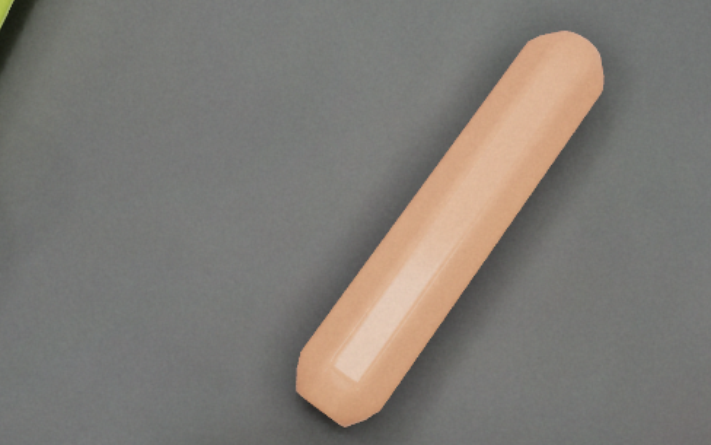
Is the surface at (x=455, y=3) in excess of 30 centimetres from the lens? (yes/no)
No.
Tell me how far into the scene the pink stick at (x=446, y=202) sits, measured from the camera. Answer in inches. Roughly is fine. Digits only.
6
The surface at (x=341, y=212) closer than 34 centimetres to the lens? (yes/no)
Yes.
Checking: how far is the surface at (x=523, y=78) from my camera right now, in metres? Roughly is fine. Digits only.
0.15
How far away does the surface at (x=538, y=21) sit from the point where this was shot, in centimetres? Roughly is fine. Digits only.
18
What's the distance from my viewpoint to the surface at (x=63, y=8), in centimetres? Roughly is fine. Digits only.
17
